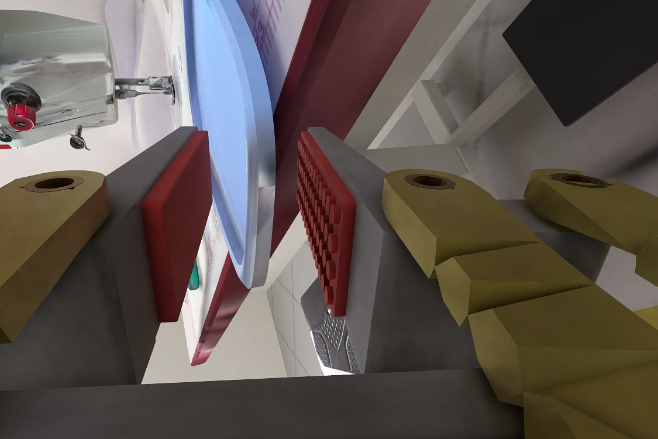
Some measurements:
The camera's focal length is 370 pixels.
Which way, up or down in its own camera frame, should the end effector shift to point directly at the spot at column 164, row 26? Reply in plain English.
Move up in the image.
Operator check: the red thread tension knob left or right of TCP? Reply in plain English.
I'd say left.
What lateral and vertical jog brings the TCP onto the line toward the spot at column 253, row 229? Round it. Reply in plain English.
Correction is 0 centimetres left and 2 centimetres down.
How far should the end effector advance along its axis to be level with the red thread tension knob? Round it. Reply in plain English.
I'd say 19 centimetres.
In the direction the gripper is pointing, how far off is the spot at column 164, row 26? Round it. Reply in plain English.
Still 36 centimetres.
How far past the fingertips, in the pointing direction, is the spot at column 253, row 229? Round it. Reply in plain English.
The spot at column 253, row 229: 1 centimetre.
